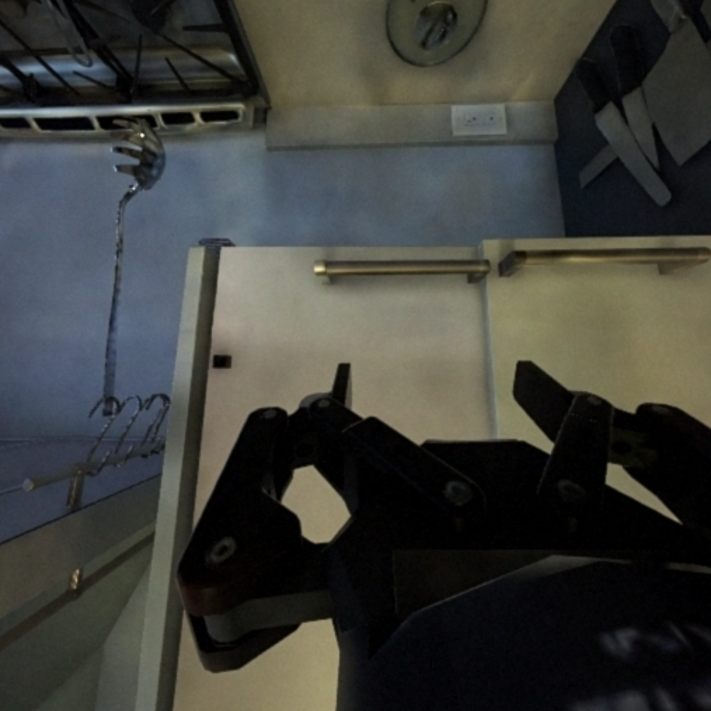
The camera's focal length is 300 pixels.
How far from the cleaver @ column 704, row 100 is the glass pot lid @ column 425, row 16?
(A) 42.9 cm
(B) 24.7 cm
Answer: A
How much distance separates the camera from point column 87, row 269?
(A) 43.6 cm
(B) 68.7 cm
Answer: B
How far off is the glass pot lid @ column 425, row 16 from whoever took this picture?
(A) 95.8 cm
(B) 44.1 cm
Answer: B
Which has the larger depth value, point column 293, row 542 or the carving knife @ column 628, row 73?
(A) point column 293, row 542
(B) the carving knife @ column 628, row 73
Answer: B
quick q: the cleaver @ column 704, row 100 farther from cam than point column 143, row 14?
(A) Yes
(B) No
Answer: B
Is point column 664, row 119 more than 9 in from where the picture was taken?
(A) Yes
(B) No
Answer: A
